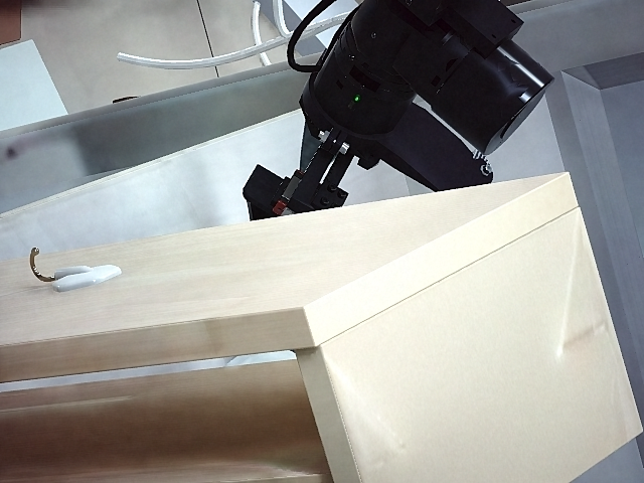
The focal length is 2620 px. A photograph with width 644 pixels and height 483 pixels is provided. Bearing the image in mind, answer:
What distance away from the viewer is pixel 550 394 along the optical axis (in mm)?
1106

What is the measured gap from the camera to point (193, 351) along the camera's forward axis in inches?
40.42

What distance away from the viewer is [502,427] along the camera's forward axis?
1076 millimetres

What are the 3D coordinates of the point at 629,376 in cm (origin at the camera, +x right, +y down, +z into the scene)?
(21.1, 9.3, 179.5)

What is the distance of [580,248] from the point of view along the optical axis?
44.87 inches

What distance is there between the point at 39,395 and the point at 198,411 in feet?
0.55

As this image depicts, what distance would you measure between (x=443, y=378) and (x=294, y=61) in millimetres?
557

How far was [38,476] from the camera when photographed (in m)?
1.15

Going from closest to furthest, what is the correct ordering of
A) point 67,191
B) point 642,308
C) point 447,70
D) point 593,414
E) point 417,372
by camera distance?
point 417,372
point 593,414
point 447,70
point 67,191
point 642,308

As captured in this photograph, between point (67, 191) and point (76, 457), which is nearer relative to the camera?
point (76, 457)

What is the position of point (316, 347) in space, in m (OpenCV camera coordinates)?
(-0.002, 0.040, 0.994)

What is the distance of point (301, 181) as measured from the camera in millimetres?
1537

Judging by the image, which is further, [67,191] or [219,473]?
[67,191]

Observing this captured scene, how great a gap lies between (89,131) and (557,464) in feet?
3.23

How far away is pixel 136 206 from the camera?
164.0 cm

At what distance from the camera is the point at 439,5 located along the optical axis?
1.47 metres

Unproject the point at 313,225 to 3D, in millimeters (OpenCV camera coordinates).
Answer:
(-4, -7, 1185)

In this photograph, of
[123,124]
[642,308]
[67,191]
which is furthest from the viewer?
[123,124]

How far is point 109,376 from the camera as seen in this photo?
159.9 centimetres

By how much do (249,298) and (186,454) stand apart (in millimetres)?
106

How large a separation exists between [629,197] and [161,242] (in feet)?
1.92

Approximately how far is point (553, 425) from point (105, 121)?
967 mm

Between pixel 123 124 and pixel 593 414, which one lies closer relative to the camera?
pixel 593 414
